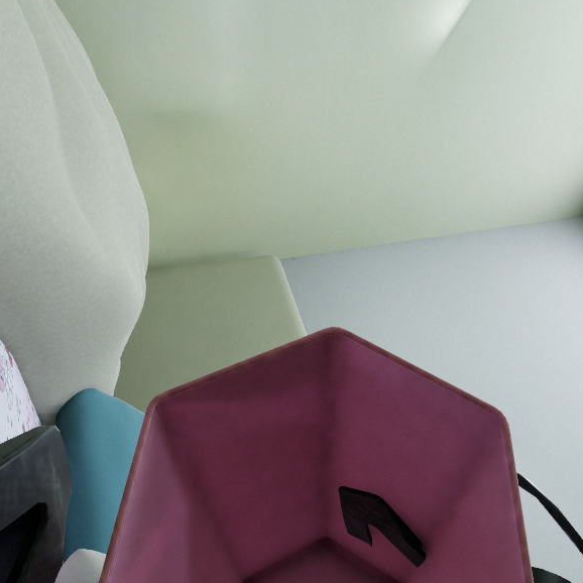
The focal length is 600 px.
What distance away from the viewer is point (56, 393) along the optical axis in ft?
4.145

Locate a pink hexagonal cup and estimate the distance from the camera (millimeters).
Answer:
(214, 486), 136 millimeters

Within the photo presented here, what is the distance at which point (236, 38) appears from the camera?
5.427 ft

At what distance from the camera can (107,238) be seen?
1128mm

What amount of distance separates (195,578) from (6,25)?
0.938 metres

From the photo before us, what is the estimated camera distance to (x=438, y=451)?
12.2 cm

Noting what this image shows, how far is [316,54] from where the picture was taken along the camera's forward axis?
68.41 inches

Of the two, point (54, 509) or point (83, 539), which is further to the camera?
point (83, 539)

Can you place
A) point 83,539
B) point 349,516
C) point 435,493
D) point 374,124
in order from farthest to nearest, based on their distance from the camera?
point 374,124 → point 83,539 → point 349,516 → point 435,493

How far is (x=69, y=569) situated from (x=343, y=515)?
901mm

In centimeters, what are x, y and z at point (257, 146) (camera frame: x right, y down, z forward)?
(-9.6, -44.8, 191.8)

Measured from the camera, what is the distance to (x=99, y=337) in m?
1.217

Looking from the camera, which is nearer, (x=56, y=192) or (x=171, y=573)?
(x=171, y=573)

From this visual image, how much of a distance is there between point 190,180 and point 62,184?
3.217 ft

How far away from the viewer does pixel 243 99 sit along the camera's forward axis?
178.8 centimetres

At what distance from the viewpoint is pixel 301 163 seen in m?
2.007

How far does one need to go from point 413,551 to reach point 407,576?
0.022m

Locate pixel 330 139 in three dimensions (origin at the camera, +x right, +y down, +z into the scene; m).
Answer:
(0.134, -0.489, 1.963)
